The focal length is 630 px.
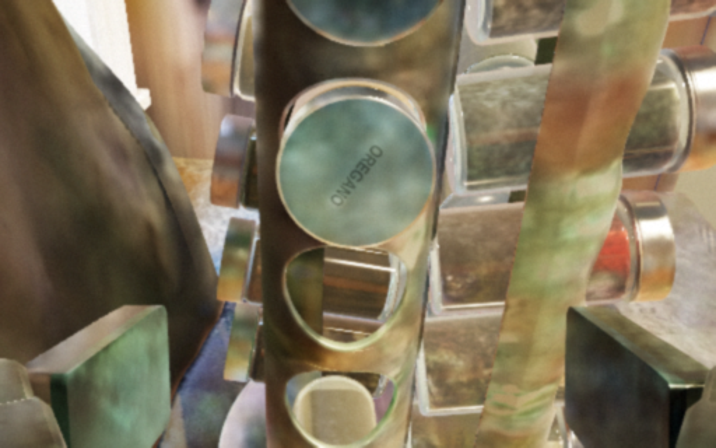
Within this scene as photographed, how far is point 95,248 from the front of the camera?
16.80 inches

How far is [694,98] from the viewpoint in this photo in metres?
0.207

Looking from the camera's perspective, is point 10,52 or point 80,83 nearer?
point 10,52

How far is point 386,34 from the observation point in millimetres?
153

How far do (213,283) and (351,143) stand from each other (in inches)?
13.88

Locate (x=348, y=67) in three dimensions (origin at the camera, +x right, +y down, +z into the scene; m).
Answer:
(-0.003, -0.045, 0.182)

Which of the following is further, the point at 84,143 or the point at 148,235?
the point at 148,235

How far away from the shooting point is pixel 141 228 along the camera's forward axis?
0.496 meters

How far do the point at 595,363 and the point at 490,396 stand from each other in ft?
0.546

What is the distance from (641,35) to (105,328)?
16.8 centimetres

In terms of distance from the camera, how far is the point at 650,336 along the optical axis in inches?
3.64

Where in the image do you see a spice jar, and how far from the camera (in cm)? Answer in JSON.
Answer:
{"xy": [350, 195], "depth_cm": 17.6}

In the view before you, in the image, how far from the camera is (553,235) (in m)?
0.216

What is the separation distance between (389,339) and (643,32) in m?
0.135

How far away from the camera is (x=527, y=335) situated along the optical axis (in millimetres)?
239

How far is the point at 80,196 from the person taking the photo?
0.426m

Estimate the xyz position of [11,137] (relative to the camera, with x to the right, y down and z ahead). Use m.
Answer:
(-0.196, -0.049, 0.359)

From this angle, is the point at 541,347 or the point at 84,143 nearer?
the point at 541,347
